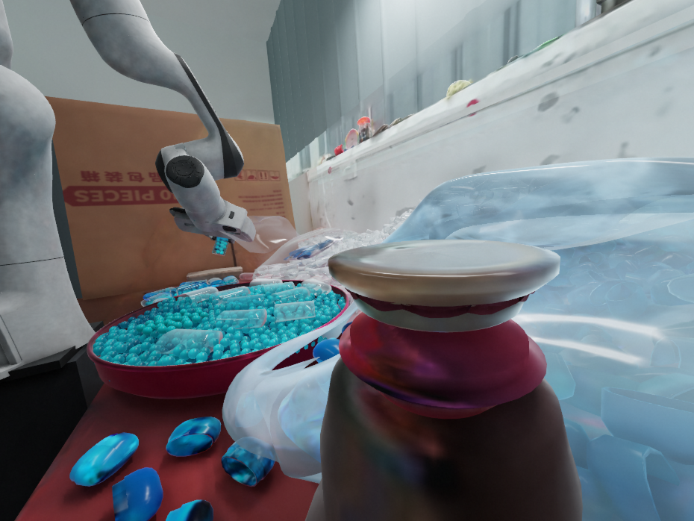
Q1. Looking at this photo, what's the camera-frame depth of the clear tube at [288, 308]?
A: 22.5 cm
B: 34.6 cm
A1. B

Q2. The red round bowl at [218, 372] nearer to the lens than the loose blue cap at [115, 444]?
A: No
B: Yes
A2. A

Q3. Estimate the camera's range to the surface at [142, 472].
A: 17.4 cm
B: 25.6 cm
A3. A

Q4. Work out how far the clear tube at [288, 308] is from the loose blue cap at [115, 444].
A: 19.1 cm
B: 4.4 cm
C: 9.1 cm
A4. A

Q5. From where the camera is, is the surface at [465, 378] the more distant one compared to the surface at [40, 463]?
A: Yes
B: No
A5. B

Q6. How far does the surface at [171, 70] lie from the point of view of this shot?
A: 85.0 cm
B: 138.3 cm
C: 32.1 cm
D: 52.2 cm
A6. D

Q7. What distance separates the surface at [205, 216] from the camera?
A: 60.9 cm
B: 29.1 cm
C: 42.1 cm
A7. A

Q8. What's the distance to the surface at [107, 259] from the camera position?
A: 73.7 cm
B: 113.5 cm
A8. A

